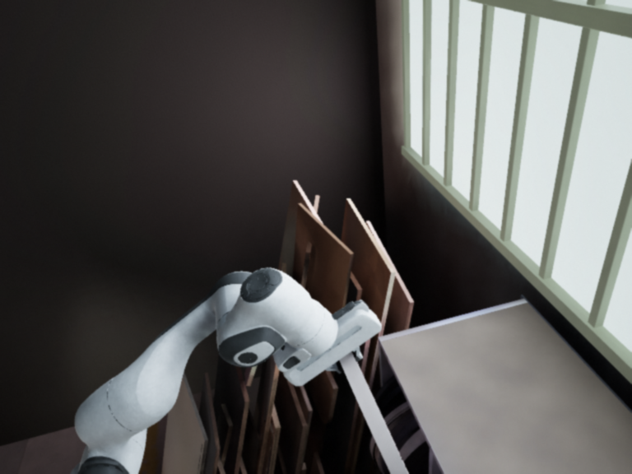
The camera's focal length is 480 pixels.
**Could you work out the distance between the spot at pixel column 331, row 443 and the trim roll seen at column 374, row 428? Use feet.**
5

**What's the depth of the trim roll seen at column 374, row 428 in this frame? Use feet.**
3

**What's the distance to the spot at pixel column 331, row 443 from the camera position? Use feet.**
7

